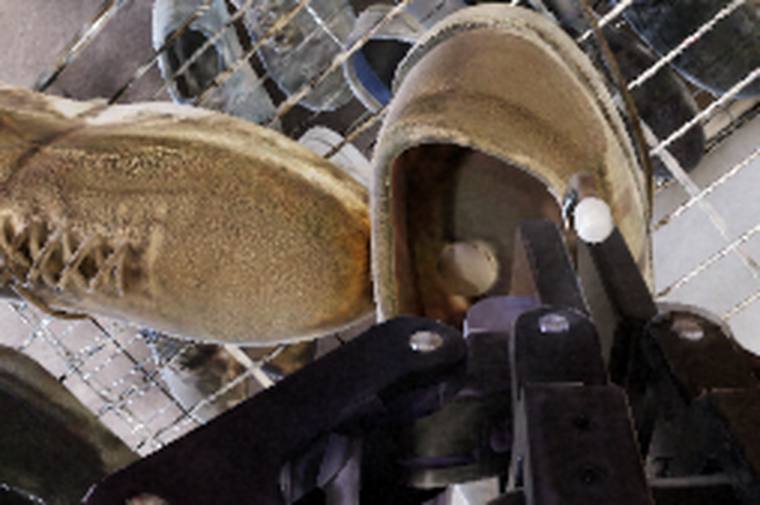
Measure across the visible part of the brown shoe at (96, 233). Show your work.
Real span ~ 10.1 cm
Opposite edges: (83, 319), (117, 105)
Apparent span = sqrt((117 - 83)**2 + (319 - 105)**2) = 217 px
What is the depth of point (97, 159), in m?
0.366
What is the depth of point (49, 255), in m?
0.349
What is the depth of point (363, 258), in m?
0.377
